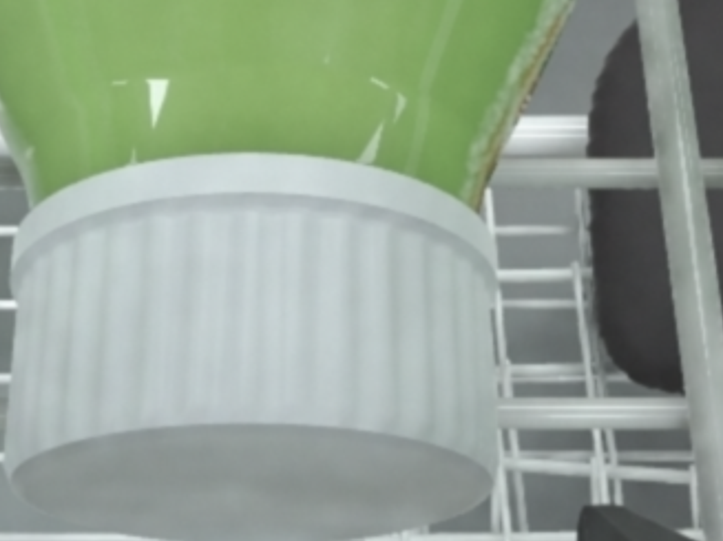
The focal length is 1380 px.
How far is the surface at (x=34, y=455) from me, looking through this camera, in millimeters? Roughly 79 millimeters.
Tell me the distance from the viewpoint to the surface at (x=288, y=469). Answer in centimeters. That's 8.1 centimeters.
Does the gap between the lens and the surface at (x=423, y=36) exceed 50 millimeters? Yes.
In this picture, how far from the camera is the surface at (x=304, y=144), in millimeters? Looks like 81 millimeters.
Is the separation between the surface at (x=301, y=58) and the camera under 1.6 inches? No.
